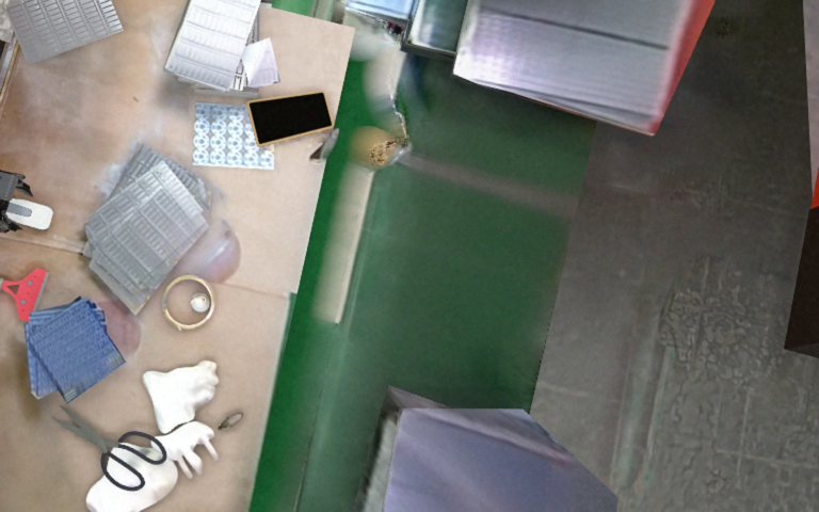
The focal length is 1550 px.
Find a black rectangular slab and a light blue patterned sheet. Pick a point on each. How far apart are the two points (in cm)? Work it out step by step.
Black rectangular slab: pixel (285, 123), depth ≈ 299.8 cm
Light blue patterned sheet: pixel (223, 145), depth ≈ 297.9 cm
Gap across the image ≈ 12.6 cm
Depth gap = 299.8 - 297.9 = 1.9 cm
Total distance = √(gap across the image² + depth gap²) = √(12.6² + 1.9²) = 12.7 cm
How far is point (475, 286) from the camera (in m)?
3.096
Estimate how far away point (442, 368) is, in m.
3.060
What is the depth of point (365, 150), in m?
3.090
